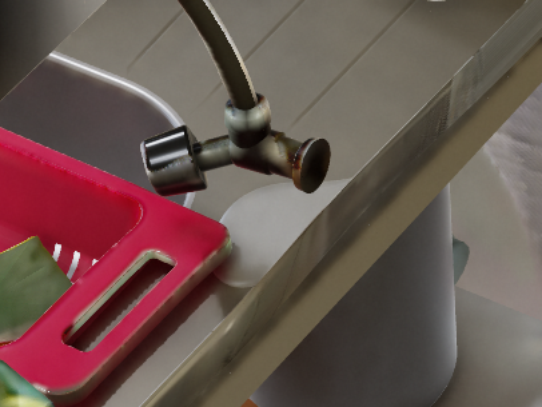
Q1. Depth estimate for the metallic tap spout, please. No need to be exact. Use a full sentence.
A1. The camera is separated from the metallic tap spout by 12 ft.

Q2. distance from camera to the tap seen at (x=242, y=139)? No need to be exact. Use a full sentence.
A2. Seen from the camera, the tap seen at (x=242, y=139) lies at a depth of 12 ft.

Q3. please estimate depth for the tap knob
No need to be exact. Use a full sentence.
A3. In this image, the depth of the tap knob is roughly 12 ft.

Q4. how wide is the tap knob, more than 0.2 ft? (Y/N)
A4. N

